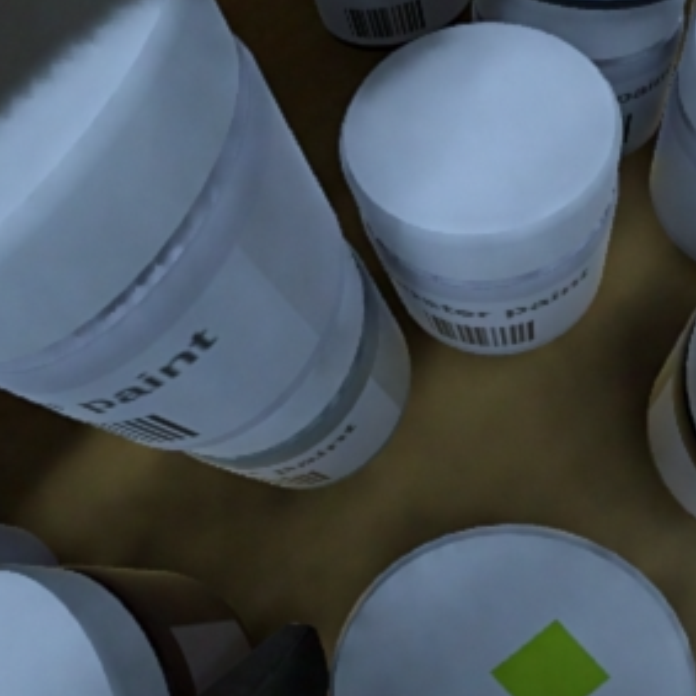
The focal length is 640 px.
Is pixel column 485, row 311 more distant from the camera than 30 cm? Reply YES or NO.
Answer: NO
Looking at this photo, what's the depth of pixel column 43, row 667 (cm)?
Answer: approximately 8.6 cm
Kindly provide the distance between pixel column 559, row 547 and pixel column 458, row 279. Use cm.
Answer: approximately 4.6 cm
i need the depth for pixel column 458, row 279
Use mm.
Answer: approximately 101 mm
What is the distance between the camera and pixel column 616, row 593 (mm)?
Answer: approximately 68 mm
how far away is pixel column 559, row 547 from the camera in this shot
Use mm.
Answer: approximately 72 mm
